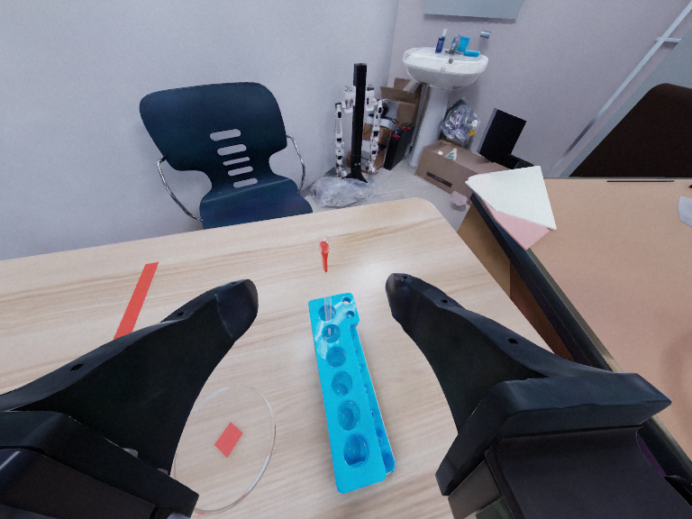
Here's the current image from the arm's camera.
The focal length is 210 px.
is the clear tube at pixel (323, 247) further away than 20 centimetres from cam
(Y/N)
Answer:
N.
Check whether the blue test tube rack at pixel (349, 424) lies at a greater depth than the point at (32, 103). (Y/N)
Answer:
N.
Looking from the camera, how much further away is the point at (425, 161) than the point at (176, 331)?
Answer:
171.5 centimetres.
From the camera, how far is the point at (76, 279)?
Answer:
32.1 centimetres.
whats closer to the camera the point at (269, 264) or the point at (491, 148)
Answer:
The point at (269, 264).
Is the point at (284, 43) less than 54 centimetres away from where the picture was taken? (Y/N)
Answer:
N.
